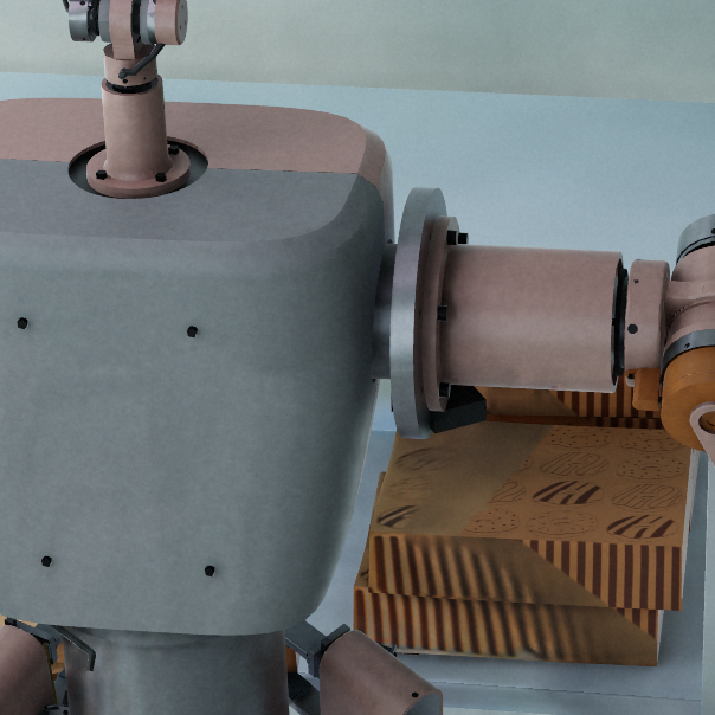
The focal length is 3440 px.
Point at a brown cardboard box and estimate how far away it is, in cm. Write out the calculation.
Position in the image: (626, 549)
Edges: (376, 505), (688, 521)
Size in the image = √((688 − 376)² + (521 − 505)²) = 312 px
Actual size ≈ 26.4 cm
Distance from the camera = focal length × actual size / size in the image = 3440 × 26.4 / 312 = 291.1 cm
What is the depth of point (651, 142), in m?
2.984
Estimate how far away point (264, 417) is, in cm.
221.1
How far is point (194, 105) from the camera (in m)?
2.335
